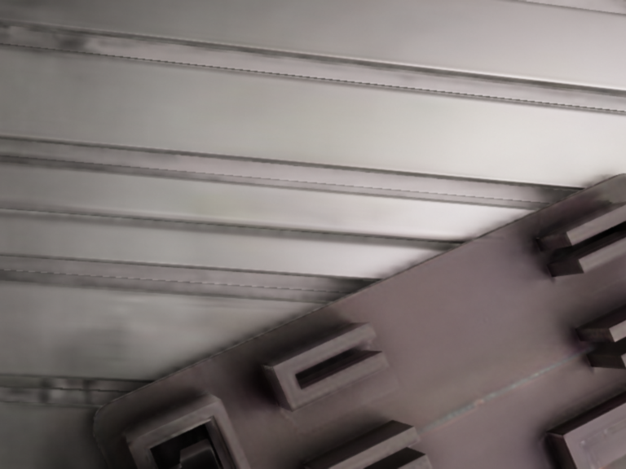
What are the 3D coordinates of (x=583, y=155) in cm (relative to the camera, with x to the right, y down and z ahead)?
(10.3, -3.0, 37.0)

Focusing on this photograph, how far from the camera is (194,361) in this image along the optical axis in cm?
33.2

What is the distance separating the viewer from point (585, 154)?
370 mm

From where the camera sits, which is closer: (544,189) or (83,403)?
(83,403)

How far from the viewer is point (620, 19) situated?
380mm

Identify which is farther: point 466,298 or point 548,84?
point 548,84

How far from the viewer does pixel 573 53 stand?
14.72 inches

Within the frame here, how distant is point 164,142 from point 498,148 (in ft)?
0.407

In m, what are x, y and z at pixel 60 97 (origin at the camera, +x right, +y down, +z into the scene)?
(-0.087, -0.047, 0.332)

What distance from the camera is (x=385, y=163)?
1.160 ft

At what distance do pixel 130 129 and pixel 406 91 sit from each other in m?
0.102

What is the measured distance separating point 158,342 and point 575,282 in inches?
5.99

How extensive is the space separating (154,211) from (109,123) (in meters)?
0.034

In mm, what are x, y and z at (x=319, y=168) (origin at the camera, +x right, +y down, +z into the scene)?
(2, -25, 361)

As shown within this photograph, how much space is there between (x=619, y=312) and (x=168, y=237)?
16.3cm

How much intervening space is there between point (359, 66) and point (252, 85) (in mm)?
46

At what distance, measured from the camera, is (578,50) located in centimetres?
37.4

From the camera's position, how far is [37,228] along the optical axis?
326 millimetres

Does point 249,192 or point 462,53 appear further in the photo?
point 462,53

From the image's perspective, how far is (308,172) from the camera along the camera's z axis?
360 millimetres

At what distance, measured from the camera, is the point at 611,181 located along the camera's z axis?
36.3 cm
